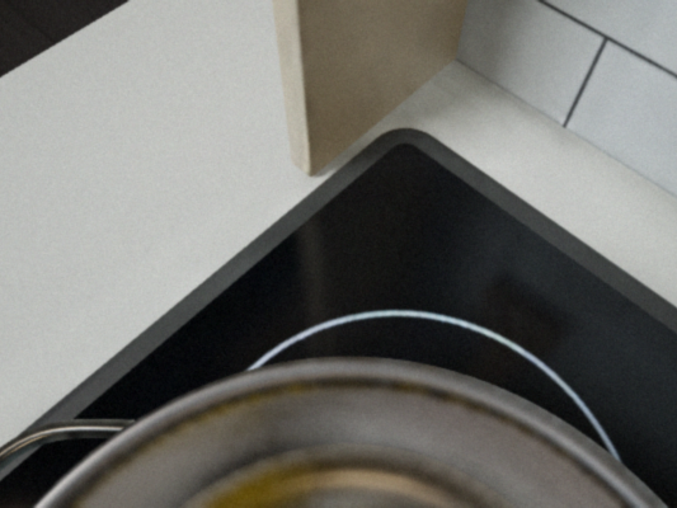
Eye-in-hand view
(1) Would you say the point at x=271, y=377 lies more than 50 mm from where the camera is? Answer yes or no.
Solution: Yes
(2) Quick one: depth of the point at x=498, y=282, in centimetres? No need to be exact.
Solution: 17 cm
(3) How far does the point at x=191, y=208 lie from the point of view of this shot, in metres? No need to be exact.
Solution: 0.19 m
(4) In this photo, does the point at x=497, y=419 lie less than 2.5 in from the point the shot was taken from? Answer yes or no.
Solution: No
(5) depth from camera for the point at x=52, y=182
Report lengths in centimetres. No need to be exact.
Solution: 19 cm
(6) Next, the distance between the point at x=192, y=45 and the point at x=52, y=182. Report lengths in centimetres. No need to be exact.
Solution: 7 cm
